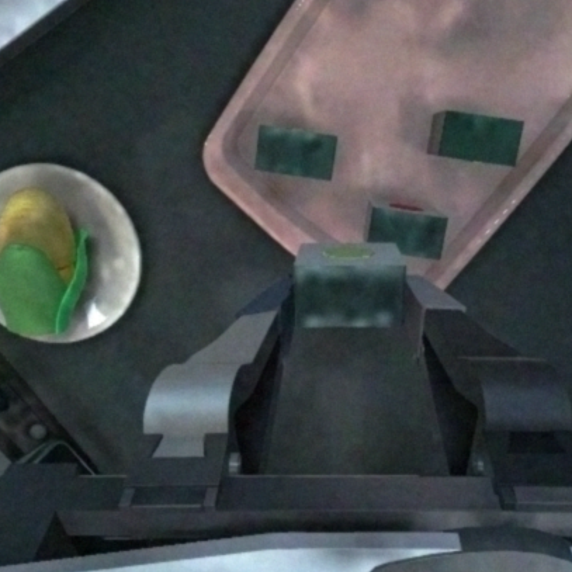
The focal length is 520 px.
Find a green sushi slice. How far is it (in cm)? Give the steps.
Position in the image: (290, 145)
Opposite edges: (257, 147), (334, 158)
Apparent span = √((334 - 257)² + (158 - 147)²) = 78 px
Actual span ≈ 3.6 cm
Depth = focal length · actual span / apparent span = 520 · 3.6 / 78 = 24.0 cm
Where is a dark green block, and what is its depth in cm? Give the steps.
Position in the image: (332, 271)
Opposite edges: (295, 285), (406, 285)
Apparent span = 406 - 295 = 111 px
Actual span ≈ 3.6 cm
Depth = focal length · actual span / apparent span = 520 · 3.6 / 111 = 16.9 cm
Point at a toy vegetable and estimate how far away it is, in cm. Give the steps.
Position in the image: (18, 249)
Opposite edges: (14, 332), (57, 202)
Apparent span = √((57 - 14)² + (332 - 202)²) = 137 px
Actual span ≈ 7.0 cm
Depth = focal length · actual span / apparent span = 520 · 7.0 / 137 = 26.6 cm
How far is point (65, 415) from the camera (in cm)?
31.4
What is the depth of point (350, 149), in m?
0.279
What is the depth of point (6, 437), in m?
0.322
